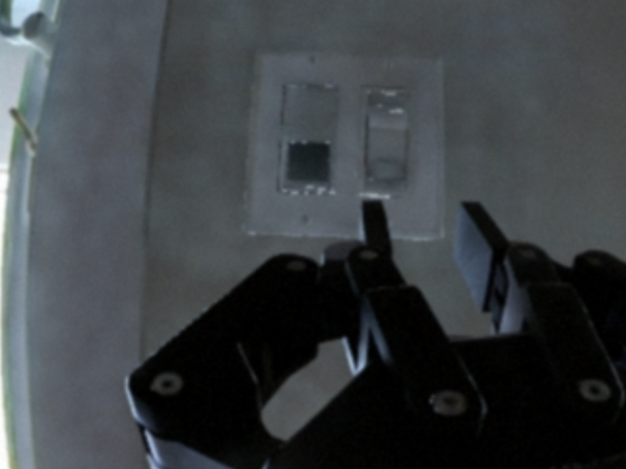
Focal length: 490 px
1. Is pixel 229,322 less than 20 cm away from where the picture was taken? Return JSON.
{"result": true}
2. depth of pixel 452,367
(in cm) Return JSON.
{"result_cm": 7.9}
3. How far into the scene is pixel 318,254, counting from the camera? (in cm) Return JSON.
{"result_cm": 28.6}
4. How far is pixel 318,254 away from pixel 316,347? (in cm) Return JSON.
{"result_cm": 16.0}
